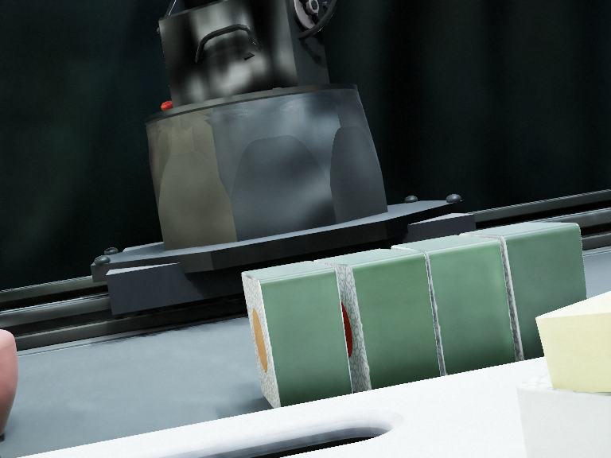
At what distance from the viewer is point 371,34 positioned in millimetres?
720

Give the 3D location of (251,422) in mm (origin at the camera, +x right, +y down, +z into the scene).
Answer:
(-13, 46, 228)

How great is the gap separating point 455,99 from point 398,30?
0.222 feet

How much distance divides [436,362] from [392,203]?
0.473 meters

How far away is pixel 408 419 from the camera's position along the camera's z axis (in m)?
0.209

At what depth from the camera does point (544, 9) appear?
0.716 meters

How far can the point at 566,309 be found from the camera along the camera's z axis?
0.126m

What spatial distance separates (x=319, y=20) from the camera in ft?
1.707

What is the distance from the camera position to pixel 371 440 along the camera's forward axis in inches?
7.75

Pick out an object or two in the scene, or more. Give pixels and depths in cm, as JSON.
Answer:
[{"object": "green blocks", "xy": [301, 308], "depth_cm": 25.2}]

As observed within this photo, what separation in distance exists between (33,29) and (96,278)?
0.263 m

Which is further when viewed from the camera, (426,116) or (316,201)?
(426,116)

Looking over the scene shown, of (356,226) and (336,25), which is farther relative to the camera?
(336,25)

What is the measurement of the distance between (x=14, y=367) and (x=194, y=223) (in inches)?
8.78

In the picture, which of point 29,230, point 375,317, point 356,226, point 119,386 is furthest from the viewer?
point 29,230

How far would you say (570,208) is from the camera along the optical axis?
717mm

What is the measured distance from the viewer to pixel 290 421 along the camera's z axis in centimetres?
22.4

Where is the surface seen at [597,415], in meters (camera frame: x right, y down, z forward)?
(0.036, 0.023, 0.118)
